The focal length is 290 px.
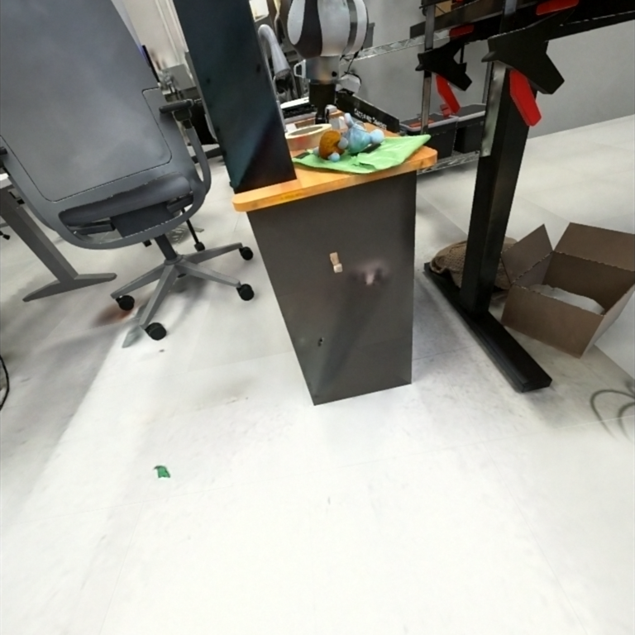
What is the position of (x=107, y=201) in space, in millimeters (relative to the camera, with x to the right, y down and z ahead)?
(-726, -401, 1014)

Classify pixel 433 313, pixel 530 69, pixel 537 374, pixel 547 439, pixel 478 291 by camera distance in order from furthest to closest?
pixel 433 313
pixel 478 291
pixel 537 374
pixel 547 439
pixel 530 69

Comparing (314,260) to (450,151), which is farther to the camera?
(450,151)

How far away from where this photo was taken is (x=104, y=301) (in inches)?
60.41

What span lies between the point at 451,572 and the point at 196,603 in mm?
462

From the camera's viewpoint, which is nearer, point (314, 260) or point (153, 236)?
point (314, 260)

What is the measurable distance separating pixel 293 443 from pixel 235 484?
6.33 inches

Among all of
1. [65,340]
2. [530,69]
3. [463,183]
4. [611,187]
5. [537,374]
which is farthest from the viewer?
[463,183]

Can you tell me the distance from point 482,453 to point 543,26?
742mm

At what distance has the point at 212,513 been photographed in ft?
2.135

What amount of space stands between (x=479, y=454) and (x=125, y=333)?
135.6 centimetres

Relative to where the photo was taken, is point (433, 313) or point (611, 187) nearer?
point (433, 313)

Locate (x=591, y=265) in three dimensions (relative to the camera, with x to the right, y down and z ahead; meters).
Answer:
(0.769, -0.145, 0.824)

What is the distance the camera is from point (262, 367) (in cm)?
95.8

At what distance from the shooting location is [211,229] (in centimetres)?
205.3

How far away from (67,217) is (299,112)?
0.866 m

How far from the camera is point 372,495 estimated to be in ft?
2.026

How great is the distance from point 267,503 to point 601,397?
0.799m

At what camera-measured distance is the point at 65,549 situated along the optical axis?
65.4cm

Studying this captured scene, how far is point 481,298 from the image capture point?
0.859 metres

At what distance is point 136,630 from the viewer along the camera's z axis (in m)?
0.528

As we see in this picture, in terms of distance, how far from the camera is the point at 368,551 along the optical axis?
21.60 inches

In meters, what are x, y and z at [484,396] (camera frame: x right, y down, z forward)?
(0.417, 0.198, 0.736)
